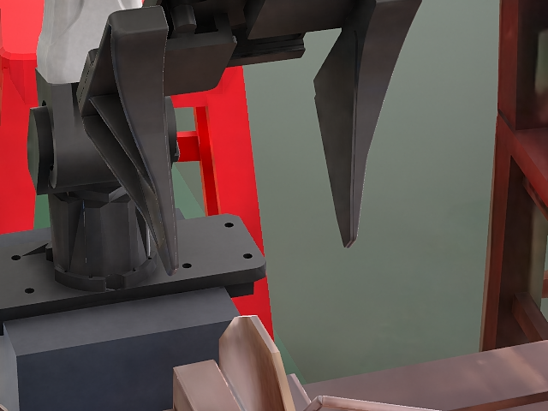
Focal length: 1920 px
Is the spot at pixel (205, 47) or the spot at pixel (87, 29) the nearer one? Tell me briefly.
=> The spot at pixel (205, 47), it seems.
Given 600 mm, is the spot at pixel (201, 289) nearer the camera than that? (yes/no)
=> no
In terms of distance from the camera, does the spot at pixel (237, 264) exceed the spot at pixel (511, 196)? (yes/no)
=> no
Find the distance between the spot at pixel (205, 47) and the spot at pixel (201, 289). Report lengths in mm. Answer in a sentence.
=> I'd say 436 mm.
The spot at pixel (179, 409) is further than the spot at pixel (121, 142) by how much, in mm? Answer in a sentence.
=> That's about 213 mm.
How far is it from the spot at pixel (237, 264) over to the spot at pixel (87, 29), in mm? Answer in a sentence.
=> That's roughly 197 mm.
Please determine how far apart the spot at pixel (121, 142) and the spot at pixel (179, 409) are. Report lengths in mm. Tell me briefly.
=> About 251 mm.
